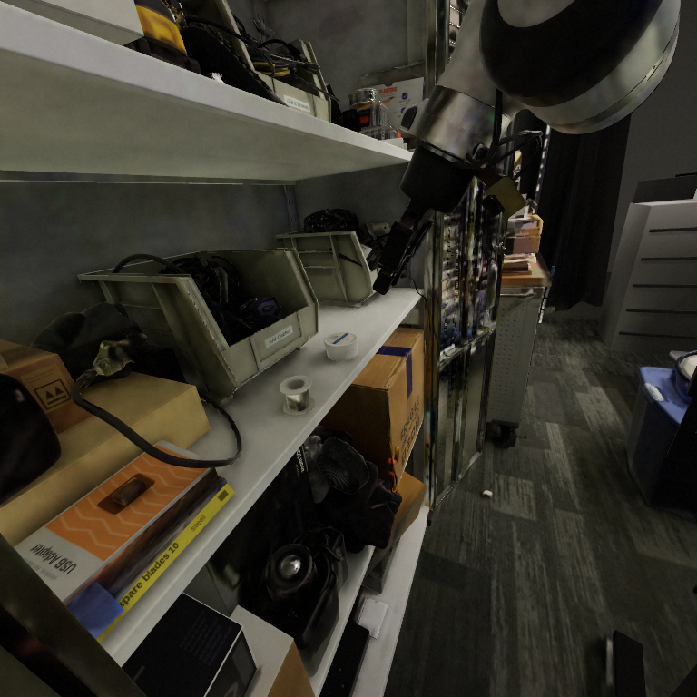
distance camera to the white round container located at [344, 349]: 491 mm
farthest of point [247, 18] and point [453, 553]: Point [453, 553]
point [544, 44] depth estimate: 180 mm
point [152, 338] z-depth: 452 mm
